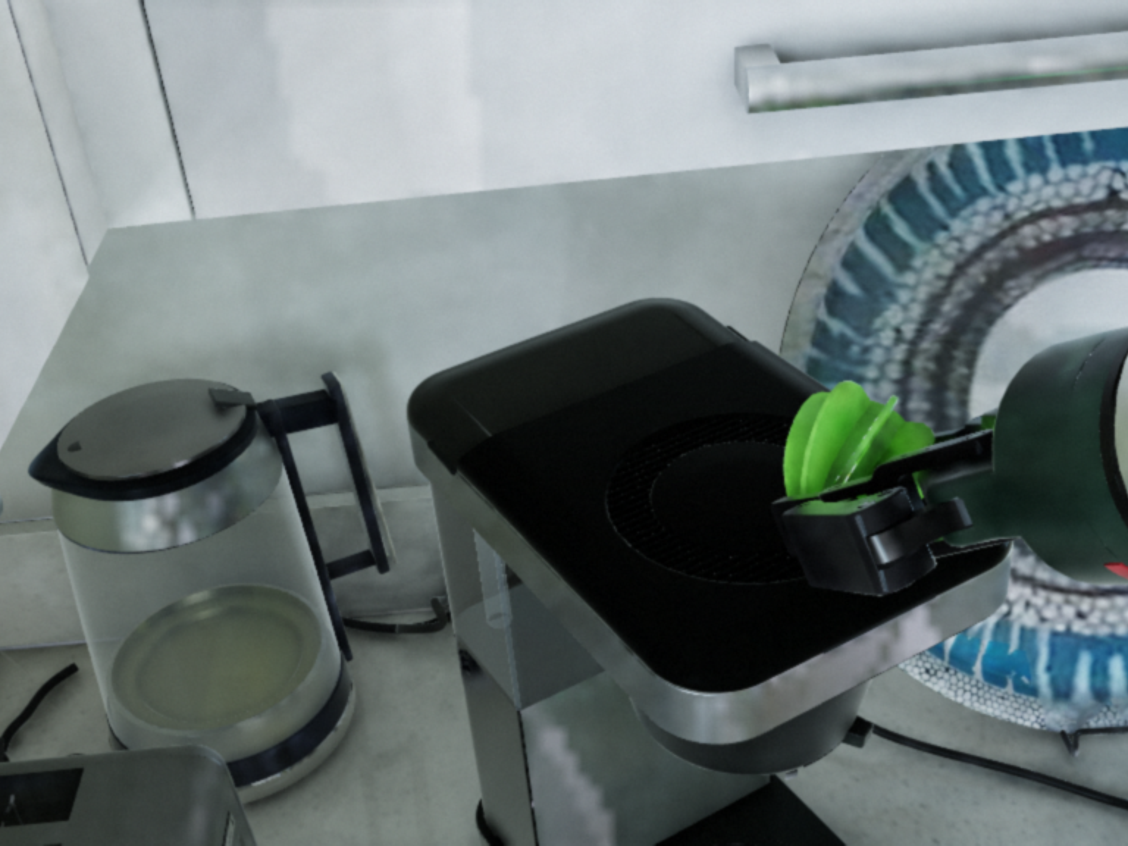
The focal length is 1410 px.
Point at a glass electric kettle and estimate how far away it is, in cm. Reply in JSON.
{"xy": [193, 495], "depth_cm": 83.0}
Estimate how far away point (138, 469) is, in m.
0.824
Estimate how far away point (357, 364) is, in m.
0.987
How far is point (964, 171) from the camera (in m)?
0.899
